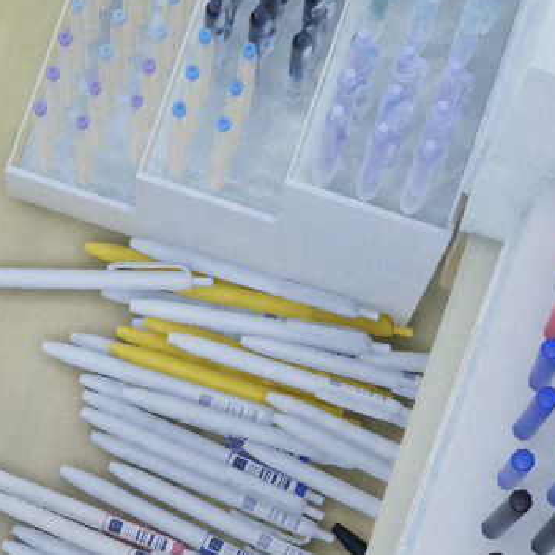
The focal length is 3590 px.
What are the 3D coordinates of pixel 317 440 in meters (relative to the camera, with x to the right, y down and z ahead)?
(0.022, 0.089, 1.956)

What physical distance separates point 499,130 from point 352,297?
0.43m

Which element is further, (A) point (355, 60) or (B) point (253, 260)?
(B) point (253, 260)

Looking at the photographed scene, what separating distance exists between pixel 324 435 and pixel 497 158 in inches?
17.31

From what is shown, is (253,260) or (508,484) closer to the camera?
(508,484)

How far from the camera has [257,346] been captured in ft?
6.47

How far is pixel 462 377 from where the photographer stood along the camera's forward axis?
5.226 ft

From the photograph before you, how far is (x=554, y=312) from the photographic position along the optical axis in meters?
1.49

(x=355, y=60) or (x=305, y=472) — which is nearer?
(x=355, y=60)

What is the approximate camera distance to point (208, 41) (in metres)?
1.78

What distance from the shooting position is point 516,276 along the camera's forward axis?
1.53 metres

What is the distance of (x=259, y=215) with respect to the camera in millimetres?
1859

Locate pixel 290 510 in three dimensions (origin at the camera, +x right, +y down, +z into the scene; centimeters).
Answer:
(0.7, 12.7, 196.8)

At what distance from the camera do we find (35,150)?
6.584 ft

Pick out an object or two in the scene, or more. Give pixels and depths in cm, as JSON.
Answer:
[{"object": "light purple pen", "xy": [454, 73], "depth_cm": 168.5}]

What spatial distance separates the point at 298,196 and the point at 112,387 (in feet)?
0.80

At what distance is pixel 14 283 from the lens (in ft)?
6.52

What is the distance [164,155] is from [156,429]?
0.16m
